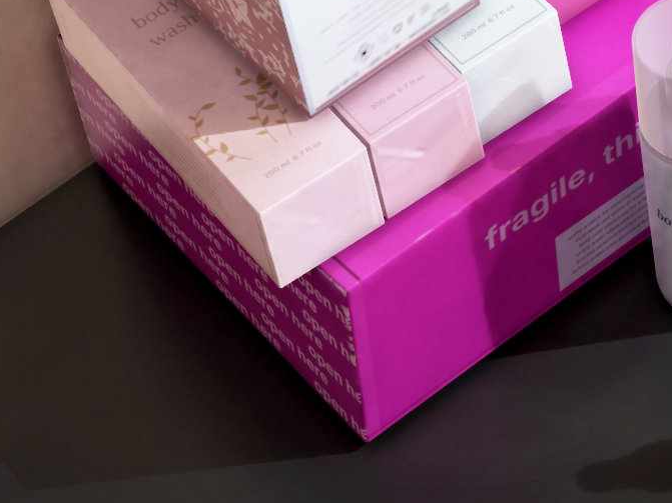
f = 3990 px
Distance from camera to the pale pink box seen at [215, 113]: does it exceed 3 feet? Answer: yes
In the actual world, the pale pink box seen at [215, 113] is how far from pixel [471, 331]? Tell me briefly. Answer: Around 0.5 feet.
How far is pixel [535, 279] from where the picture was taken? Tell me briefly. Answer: 5.9 feet from the camera.
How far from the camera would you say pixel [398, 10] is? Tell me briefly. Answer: About 5.6 feet.
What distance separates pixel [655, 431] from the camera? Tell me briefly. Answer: That's 5.8 feet.
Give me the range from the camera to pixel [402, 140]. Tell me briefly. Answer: Approximately 5.6 feet.
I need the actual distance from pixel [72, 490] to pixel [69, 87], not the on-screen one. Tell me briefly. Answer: ~0.6 feet
